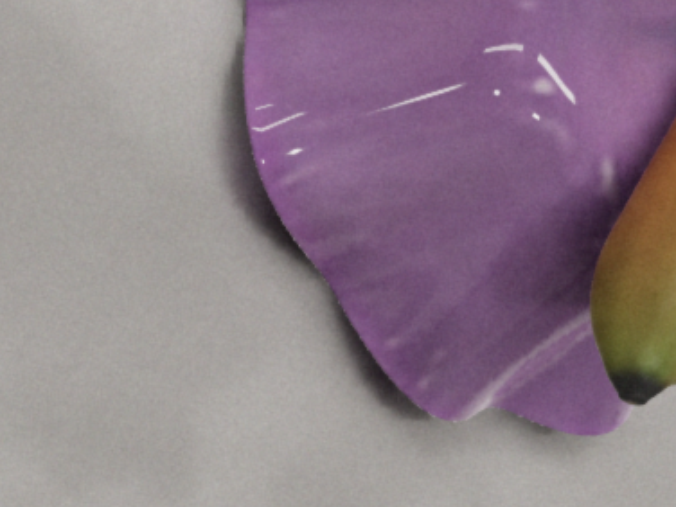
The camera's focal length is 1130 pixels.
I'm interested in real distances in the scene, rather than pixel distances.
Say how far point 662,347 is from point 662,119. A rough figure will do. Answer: 7 cm
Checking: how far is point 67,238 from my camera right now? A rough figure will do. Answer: 25 cm
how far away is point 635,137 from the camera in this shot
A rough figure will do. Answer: 27 cm
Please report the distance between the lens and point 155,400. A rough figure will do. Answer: 26 cm
